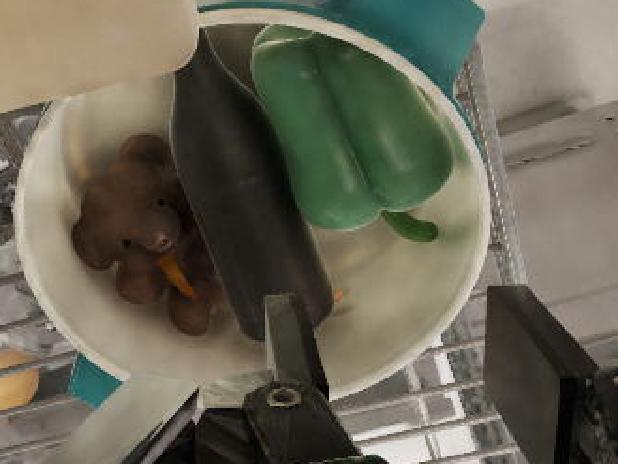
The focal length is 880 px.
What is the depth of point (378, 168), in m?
0.235
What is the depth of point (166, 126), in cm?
27.8
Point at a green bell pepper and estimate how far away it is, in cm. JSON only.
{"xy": [380, 143], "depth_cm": 23.3}
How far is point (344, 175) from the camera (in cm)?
23.7
